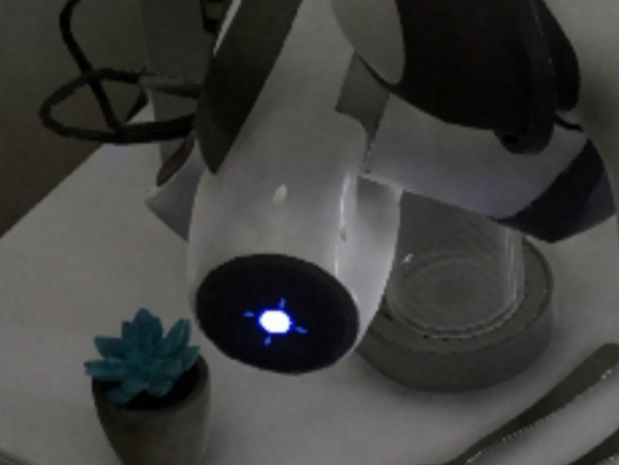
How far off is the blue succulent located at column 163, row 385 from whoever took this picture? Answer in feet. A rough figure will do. It's about 8 ft away.
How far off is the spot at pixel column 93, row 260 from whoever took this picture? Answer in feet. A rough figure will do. It's about 9 ft away.
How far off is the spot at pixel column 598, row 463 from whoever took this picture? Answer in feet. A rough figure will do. It's about 8 ft away.
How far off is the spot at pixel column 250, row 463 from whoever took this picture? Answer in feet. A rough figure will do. It's about 8 ft away.
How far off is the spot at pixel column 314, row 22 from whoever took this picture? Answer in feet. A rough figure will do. It's about 6 ft away.
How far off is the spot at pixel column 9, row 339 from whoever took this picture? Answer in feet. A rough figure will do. It's about 8 ft away.
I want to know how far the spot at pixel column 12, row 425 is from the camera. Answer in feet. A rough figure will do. Roughly 8 ft.
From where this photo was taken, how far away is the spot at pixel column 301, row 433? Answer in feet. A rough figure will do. Close to 8 ft.
